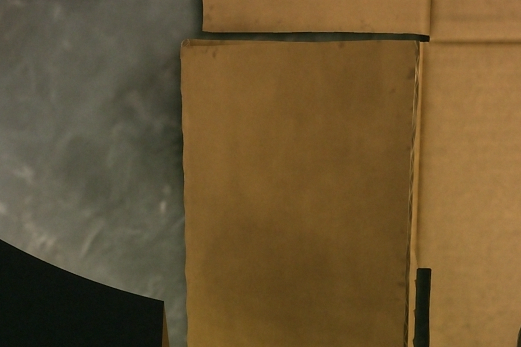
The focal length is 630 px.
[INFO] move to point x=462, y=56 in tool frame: 43 millimetres right, 30 millimetres up, 63 millimetres forward
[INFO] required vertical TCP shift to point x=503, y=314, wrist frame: 35 millimetres down
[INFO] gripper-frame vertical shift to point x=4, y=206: 10 millimetres down
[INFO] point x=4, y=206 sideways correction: 79 millimetres left
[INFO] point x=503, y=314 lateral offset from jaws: 57 millimetres right
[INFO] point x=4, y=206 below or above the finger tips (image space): above
